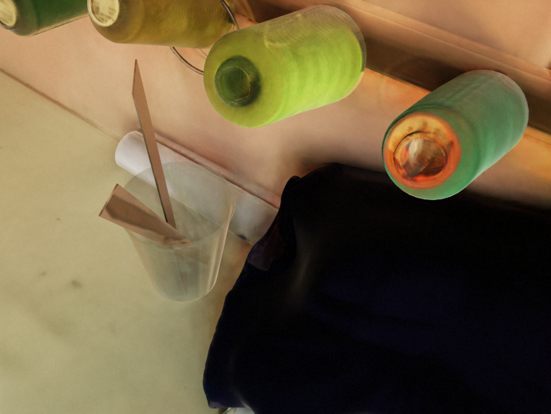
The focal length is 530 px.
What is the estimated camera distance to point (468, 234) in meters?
0.37

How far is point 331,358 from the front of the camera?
0.36 m

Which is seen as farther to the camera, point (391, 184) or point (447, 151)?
point (391, 184)

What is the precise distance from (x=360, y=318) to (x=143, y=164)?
345 mm

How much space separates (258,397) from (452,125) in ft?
0.80

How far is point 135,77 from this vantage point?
0.44 metres

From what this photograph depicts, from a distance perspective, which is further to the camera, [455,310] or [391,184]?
[391,184]

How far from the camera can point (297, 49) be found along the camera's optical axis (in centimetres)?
29.7

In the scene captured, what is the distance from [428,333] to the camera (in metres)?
0.34

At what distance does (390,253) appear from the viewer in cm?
35.0

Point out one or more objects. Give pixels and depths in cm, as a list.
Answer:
- flat brown strip (117, 201): 36.9 cm
- teal thread cone (426, 152): 27.2 cm
- light green thread cone (291, 52): 29.1 cm
- long cardboard strip (140, 100): 43.9 cm

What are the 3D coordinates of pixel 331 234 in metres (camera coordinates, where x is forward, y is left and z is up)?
(0.391, -0.041, -0.020)

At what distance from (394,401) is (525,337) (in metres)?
0.10

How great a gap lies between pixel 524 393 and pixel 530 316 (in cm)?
5.2

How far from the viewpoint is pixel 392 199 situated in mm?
408

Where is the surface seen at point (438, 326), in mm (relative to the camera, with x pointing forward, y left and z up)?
(337, -103, -76)

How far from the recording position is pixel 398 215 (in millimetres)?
388

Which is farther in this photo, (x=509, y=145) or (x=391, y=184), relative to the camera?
(x=391, y=184)
